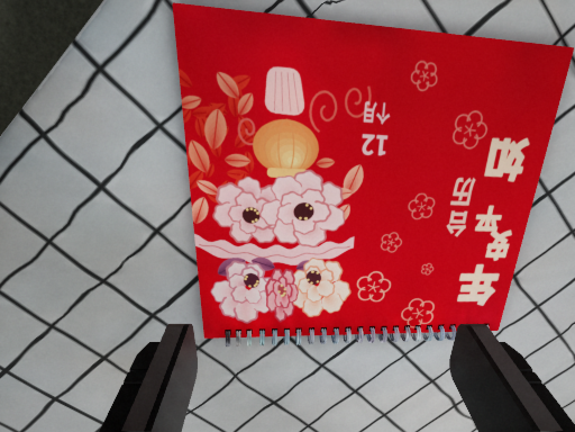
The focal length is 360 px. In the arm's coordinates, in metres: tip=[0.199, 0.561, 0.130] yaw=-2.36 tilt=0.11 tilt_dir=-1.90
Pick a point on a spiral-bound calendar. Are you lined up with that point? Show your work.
Spiral-bound calendar: at (294, 237)
Spot straight below the gripper: (292, 222)
Error right in the picture ≈ 0.001 m
Error up in the picture ≈ -0.010 m
Picture right, in the arm's axes = (cos(yaw), sin(yaw)) = (cos(-2.36), sin(-2.36)) = (-0.710, -0.704)
Picture up, in the arm's axes = (-sin(yaw), cos(yaw)) = (0.704, -0.710)
Move = error right · picture right + error up · picture up = 0.001 · (-0.710, -0.704) + (-0.010) · (0.704, -0.710) = (-0.008, 0.006) m
New position = tip + move = (0.199, 0.561) + (-0.008, 0.006) = (0.191, 0.567) m
Length of the move = √((-0.008)² + 0.006²) = 0.010 m
Lined up (within 0.02 m)? 0.010 < 0.02, so yes
